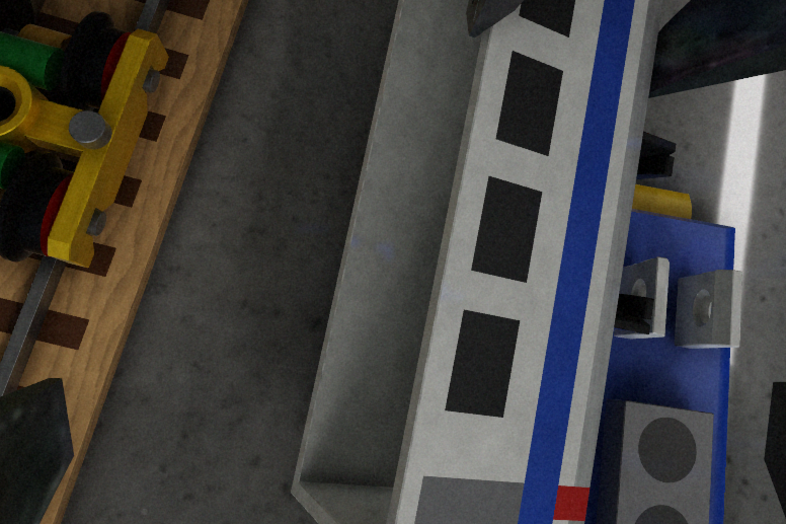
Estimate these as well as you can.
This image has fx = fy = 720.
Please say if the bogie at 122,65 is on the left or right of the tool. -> Left
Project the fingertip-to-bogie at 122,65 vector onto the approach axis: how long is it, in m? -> 0.132 m
